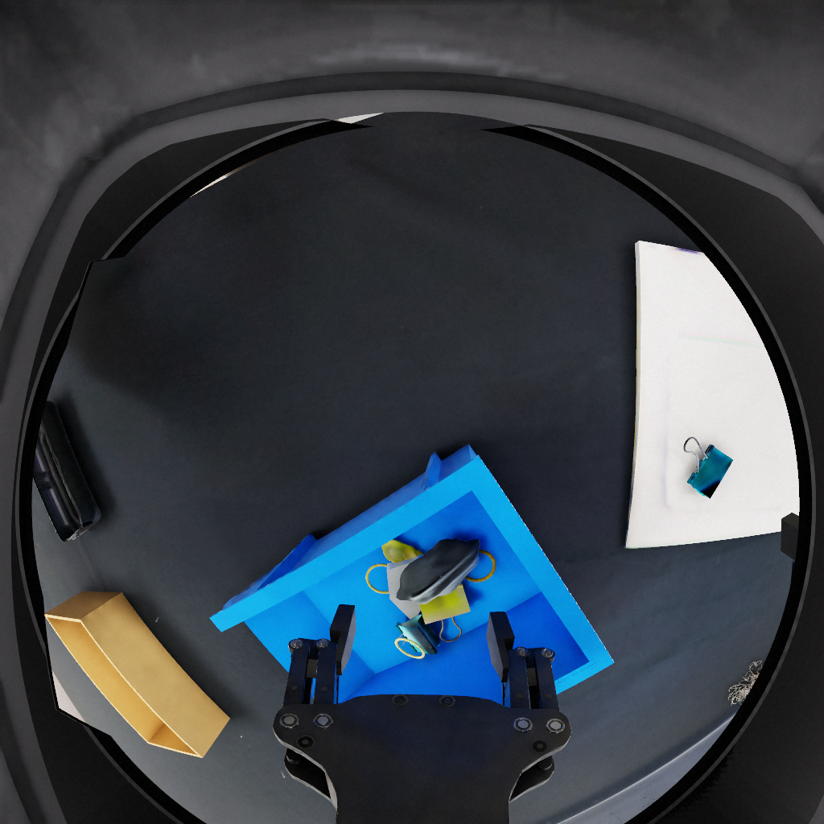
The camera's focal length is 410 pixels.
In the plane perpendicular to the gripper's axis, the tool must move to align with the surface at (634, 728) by 170 mm to the right and 160 mm down.
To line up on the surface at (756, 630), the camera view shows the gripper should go down.
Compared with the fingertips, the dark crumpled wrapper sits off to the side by 19 mm to the right.
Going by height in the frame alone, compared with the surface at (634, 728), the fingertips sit higher.
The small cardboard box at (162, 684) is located 242 mm from the end effector's fingertips.
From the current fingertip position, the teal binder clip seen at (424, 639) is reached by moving 2 mm to the right, 42 mm down and 39 mm forward.
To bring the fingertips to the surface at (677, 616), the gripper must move 172 mm to the right, 48 mm down and 40 mm forward.
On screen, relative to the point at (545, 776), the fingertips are higher.
